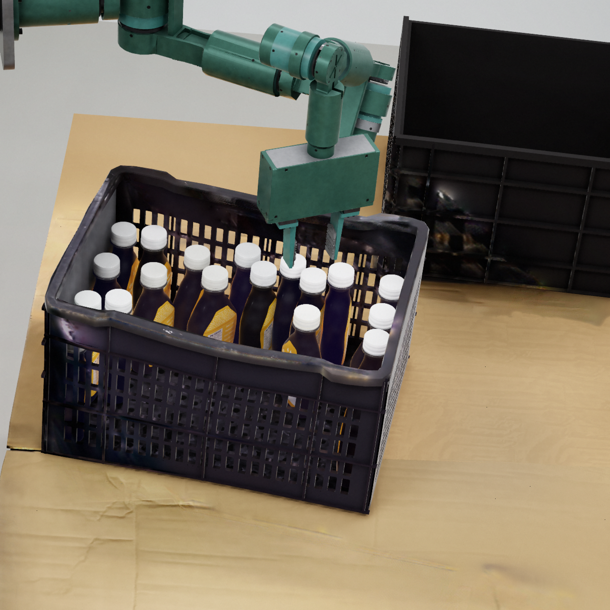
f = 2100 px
distance camera to the syrup bottle at (344, 272) (m):
2.95
the black crate at (226, 408) distance from viewpoint (m):
2.96
nearer of point (465, 32) and point (361, 176):
point (361, 176)
estimated depth of point (492, 609) (m):
2.73
point (328, 133) z-depth (m):
2.66
camera range to point (388, 250) (m):
2.97
point (180, 318) distance from lens (m):
2.99
